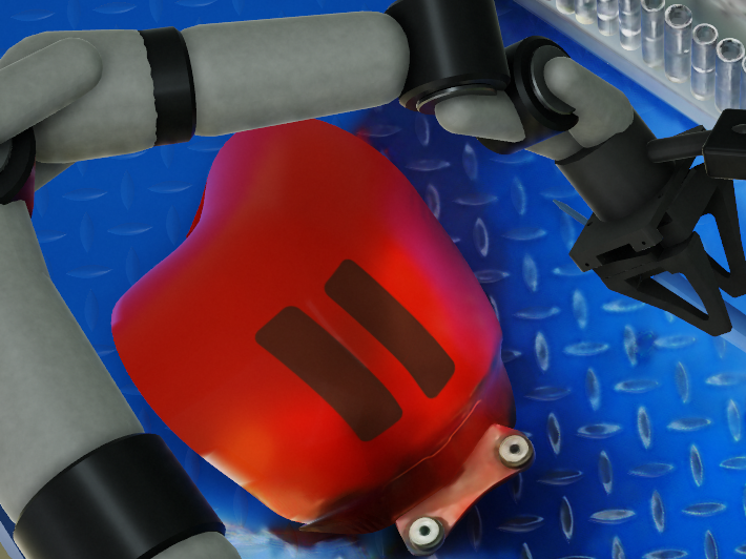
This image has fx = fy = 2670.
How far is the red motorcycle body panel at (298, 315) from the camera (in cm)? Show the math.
True size ~ 28.1 cm
Endpoints: (199, 203), (471, 509)
Size in the image = sqrt((471 - 199)**2 + (509 - 203)**2) = 409 px
Distance = focal length * true size / size in the image = 2670 * 28.1 / 409 = 183.4 cm
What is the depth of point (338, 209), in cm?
175.0
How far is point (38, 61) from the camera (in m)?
1.395
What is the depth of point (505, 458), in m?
1.753
